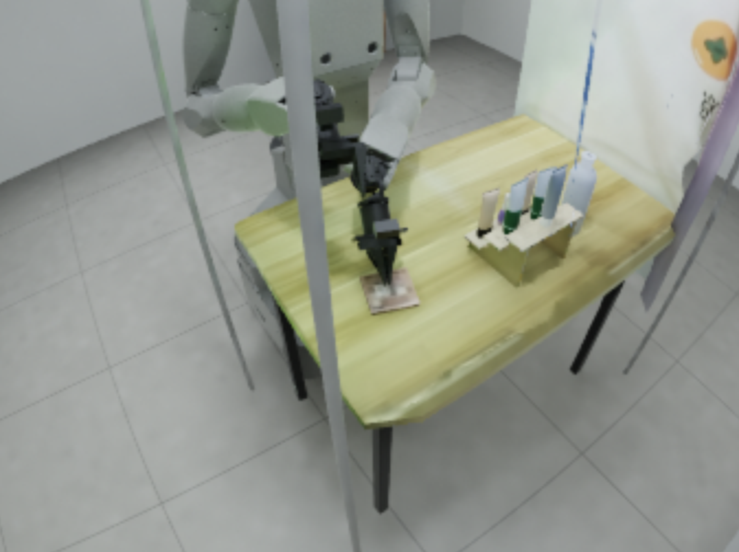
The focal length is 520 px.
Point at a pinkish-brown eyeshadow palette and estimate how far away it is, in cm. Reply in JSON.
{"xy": [404, 290], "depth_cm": 102.6}
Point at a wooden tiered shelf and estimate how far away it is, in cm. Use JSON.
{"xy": [507, 261], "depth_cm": 103.4}
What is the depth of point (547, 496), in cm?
142.4
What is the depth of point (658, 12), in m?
1.031
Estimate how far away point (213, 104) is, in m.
1.072
